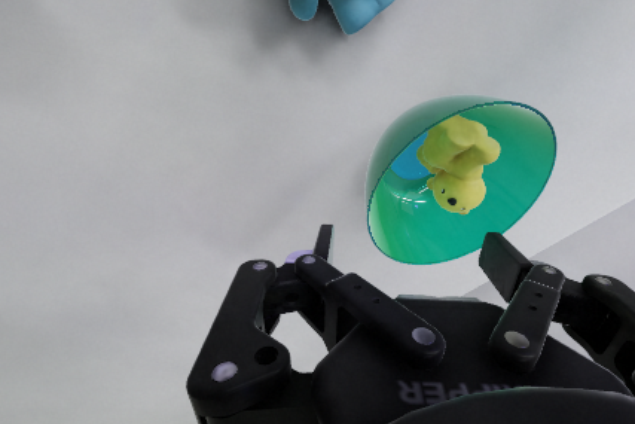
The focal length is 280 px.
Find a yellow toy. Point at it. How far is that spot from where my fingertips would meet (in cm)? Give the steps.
Where the fingertips would meet: pixel (406, 232), depth ≈ 17.3 cm
Yellow toy: pixel (460, 167), depth ≈ 24.2 cm
Ahead = object depth − fingertip depth = 24.2 − 17.3 = 6.9 cm
Right of the fingertips ≈ 6.0 cm
Down from the fingertips ≈ -5.9 cm
Distance = √(ahead² + right² + down²) = √(6.9² + 6.0² + (-5.9)²) = 10.9 cm
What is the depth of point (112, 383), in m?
0.459
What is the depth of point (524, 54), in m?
0.236
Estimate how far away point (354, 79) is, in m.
0.219
